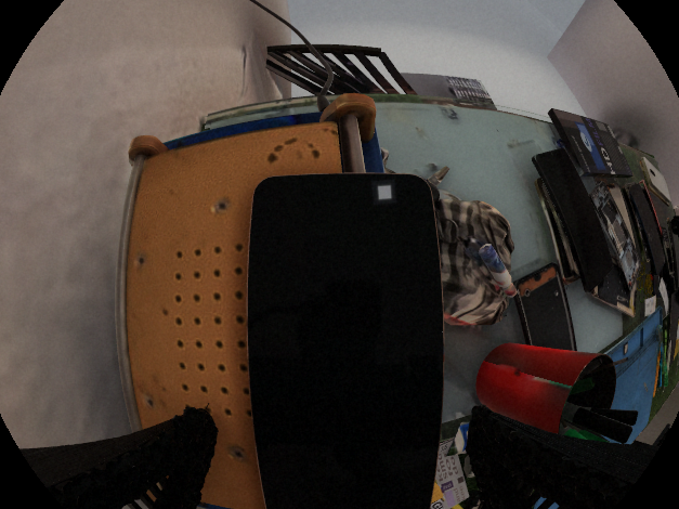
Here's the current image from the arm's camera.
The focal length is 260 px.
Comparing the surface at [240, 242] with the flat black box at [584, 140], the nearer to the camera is the surface at [240, 242].
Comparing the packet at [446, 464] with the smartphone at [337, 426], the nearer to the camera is the smartphone.
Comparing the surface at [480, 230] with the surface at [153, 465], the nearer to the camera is the surface at [153, 465].
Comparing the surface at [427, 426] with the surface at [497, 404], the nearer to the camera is the surface at [427, 426].
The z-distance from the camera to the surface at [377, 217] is 9.6 centimeters.
